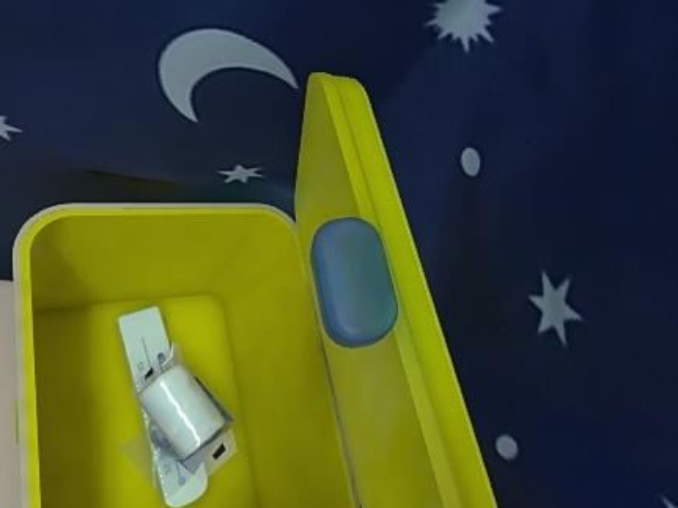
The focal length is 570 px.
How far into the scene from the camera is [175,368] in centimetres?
39.6

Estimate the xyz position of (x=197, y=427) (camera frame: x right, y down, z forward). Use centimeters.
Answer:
(-9.0, 11.1, 38.6)

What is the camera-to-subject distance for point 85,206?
1.084 feet

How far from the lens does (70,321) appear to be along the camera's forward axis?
1.398 ft

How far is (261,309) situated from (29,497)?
0.182m

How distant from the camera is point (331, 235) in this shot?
20.6 centimetres

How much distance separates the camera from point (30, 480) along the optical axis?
278 mm

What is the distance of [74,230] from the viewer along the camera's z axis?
34.0cm

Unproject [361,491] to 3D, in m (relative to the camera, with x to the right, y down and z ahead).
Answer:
(0.014, 0.133, 0.329)

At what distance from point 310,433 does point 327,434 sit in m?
0.020

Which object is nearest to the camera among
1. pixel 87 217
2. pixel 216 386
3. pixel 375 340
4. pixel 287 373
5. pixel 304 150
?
pixel 375 340

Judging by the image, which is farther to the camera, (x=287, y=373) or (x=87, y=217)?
(x=287, y=373)

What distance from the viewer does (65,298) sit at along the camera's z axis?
416 millimetres

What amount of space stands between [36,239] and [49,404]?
136mm

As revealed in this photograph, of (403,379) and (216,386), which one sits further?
(216,386)

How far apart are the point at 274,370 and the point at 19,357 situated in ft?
0.529

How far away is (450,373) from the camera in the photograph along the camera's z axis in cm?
20.7
